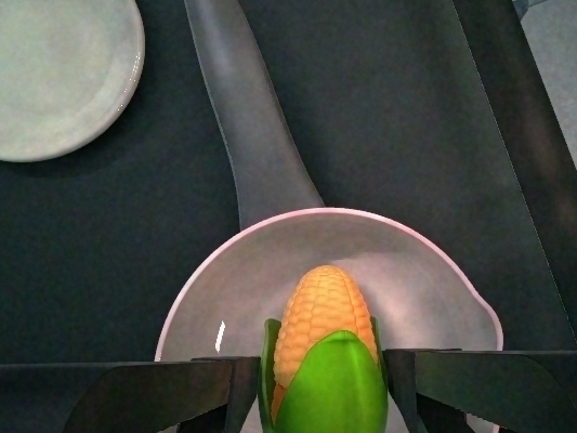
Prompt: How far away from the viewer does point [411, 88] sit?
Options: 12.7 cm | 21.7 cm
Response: 12.7 cm

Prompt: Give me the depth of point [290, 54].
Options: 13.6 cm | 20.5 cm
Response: 13.6 cm

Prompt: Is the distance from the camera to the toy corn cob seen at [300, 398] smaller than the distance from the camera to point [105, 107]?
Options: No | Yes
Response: Yes

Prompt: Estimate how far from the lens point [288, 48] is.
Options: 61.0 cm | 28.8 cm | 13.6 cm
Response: 13.6 cm

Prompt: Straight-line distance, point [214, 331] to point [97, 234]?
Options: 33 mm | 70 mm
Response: 70 mm

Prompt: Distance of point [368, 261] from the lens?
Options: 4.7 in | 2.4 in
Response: 4.7 in

